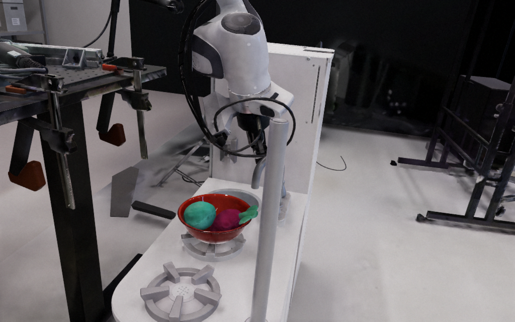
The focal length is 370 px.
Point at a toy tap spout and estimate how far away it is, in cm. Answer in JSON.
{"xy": [254, 182], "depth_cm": 86.0}
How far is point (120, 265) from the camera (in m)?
1.356
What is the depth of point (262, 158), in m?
0.863
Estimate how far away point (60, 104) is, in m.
0.660
